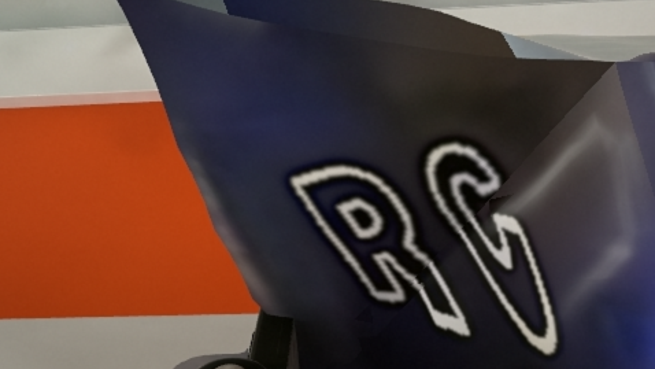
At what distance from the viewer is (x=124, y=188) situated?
62.9cm

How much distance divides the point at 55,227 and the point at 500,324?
533 mm

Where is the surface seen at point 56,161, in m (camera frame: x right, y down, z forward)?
(-0.210, -0.018, 0.659)

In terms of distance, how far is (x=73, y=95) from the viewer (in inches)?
27.67

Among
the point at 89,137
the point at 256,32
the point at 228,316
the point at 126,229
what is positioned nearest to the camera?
the point at 256,32

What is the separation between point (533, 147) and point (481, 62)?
1.4cm

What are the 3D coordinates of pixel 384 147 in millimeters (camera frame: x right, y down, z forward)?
(8, -5, 115)

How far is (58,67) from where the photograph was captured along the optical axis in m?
0.731

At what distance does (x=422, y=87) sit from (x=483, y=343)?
1.56 inches

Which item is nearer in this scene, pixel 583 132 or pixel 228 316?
pixel 583 132

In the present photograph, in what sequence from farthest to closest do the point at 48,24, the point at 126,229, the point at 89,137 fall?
the point at 48,24 → the point at 89,137 → the point at 126,229

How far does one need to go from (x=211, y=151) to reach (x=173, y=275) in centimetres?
45.6

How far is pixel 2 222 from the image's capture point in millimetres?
613

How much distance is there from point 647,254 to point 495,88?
2.9 cm

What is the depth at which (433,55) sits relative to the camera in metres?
0.107

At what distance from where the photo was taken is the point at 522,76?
0.109 metres

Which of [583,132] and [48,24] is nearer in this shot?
[583,132]

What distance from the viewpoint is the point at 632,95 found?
10.8 centimetres

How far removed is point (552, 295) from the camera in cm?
11.4

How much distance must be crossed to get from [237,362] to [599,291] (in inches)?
2.00

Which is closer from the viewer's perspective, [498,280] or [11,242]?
[498,280]

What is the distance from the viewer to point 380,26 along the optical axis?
10.8 centimetres

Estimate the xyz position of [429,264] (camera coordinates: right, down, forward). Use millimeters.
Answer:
(15, 12, 125)
